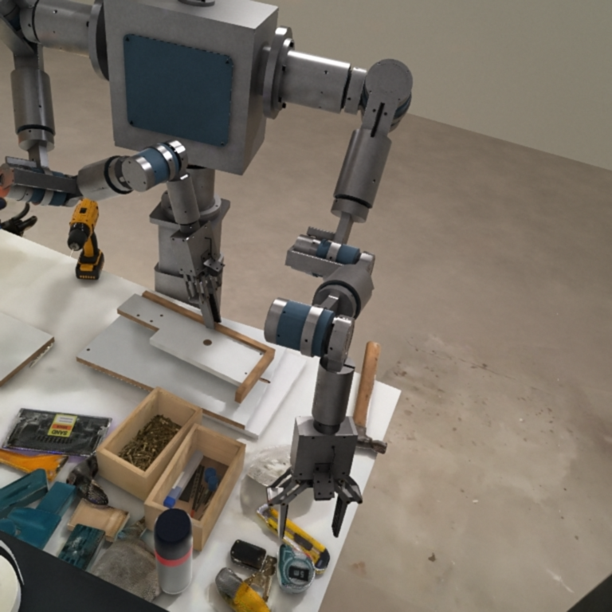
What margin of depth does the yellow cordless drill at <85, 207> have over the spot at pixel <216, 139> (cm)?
21.0
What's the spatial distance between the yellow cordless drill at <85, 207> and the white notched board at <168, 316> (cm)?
33.9
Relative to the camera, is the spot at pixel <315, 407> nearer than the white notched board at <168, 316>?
Yes
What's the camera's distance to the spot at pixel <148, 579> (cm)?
84.7
